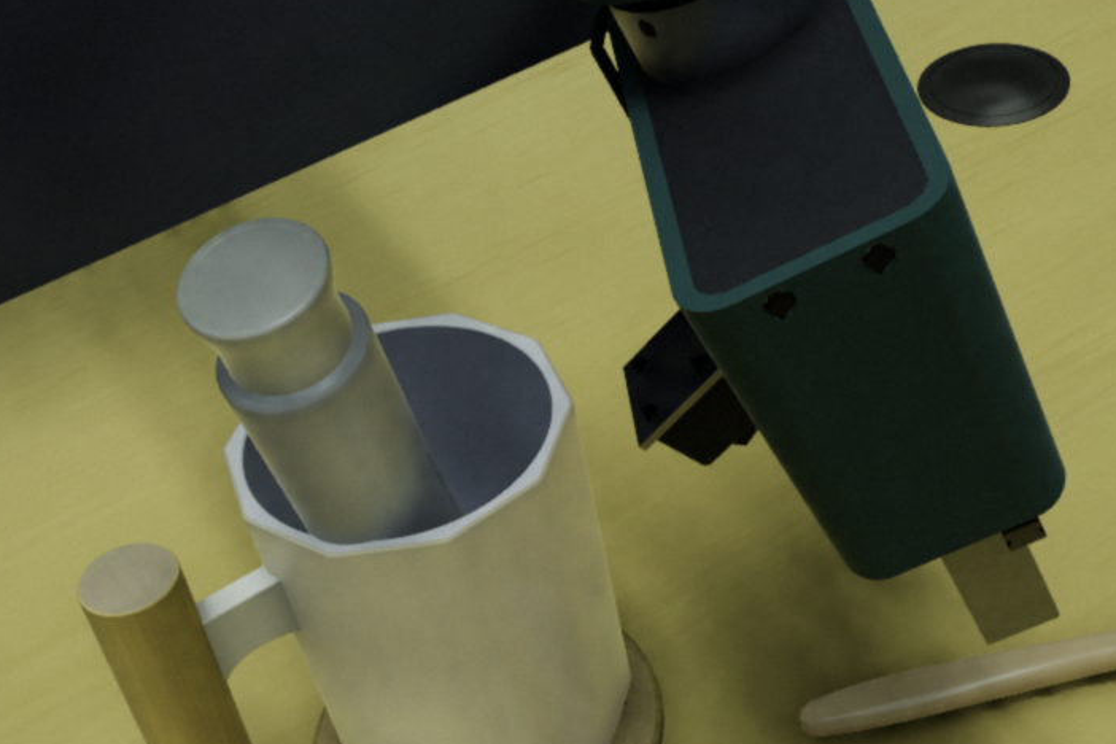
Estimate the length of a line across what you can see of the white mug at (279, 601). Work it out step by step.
Real span ≈ 12.1 cm
Edge pixels: (97, 640), (600, 534)
Span in pixels = √((600 − 97)² + (640 − 534)²) = 514 px
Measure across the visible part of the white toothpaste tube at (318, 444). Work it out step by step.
Real span ≈ 3.3 cm
Edge pixels: (270, 469), (406, 401)
Span in pixels = √((406 − 270)² + (469 − 401)²) = 152 px
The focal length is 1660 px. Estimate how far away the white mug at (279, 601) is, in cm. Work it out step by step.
Depth = focal length × real span ÷ span in pixels = 1660 × 12.1 ÷ 514 = 39.1 cm
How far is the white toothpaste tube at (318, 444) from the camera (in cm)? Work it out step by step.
Depth = focal length × real span ÷ span in pixels = 1660 × 3.3 ÷ 152 = 36.0 cm
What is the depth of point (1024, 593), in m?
0.371
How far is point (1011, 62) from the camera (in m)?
0.663
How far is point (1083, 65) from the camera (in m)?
0.658
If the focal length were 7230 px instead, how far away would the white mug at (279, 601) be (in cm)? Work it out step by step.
Depth = focal length × real span ÷ span in pixels = 7230 × 12.1 ÷ 514 = 170.2 cm
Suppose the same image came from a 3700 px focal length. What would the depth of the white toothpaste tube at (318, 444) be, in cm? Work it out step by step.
Depth = focal length × real span ÷ span in pixels = 3700 × 3.3 ÷ 152 = 80.3 cm
